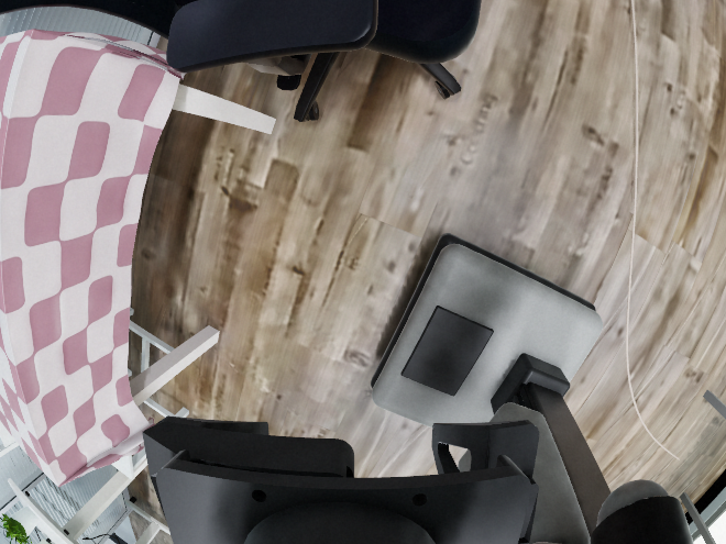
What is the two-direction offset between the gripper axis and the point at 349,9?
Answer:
Left 0.2 inches, then up 13.1 inches.
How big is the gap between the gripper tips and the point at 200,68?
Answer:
Approx. 14.8 inches.
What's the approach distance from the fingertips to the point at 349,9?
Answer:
Approx. 2.6 inches.
